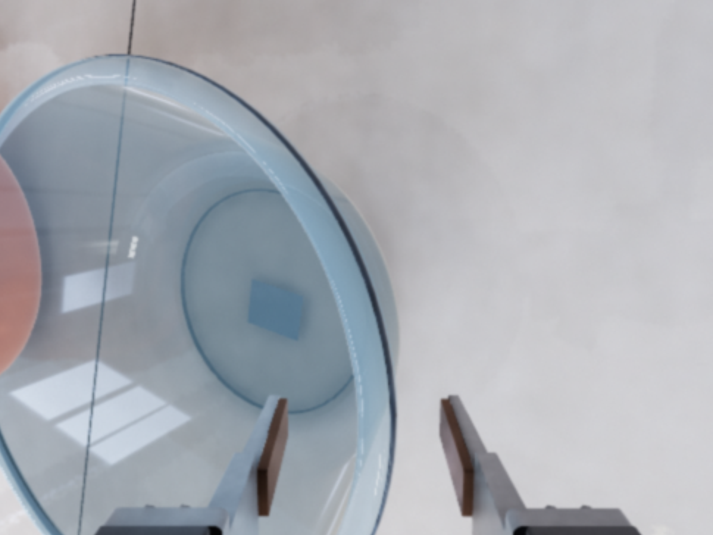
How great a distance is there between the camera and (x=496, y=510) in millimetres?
136

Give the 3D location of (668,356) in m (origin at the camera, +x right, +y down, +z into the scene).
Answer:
(0.134, 0.038, 0.242)

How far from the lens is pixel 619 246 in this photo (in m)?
0.242

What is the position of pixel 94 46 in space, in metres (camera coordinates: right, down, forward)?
(-0.175, -0.149, 0.370)

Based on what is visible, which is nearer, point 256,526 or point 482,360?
point 256,526

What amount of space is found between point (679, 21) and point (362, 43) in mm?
141

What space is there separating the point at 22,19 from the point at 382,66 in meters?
0.294

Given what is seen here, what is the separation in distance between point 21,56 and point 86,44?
0.073 meters

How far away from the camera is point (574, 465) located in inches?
10.67

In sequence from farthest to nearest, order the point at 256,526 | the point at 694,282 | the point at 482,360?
the point at 482,360, the point at 694,282, the point at 256,526

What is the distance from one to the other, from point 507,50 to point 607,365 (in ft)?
0.487

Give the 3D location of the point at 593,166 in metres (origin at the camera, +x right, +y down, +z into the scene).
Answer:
(0.103, -0.044, 0.241)

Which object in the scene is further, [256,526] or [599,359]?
[599,359]

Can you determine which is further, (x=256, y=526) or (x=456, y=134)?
(x=456, y=134)

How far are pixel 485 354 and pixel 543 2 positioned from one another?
165 millimetres

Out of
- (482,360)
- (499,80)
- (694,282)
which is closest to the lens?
(694,282)

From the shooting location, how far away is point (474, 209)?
269mm

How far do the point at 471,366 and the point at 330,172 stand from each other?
126mm

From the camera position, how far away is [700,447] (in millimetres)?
243

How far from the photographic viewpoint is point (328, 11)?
28.5 centimetres

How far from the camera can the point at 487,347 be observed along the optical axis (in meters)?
0.280

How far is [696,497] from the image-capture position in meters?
0.248

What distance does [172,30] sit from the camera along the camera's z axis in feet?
1.103
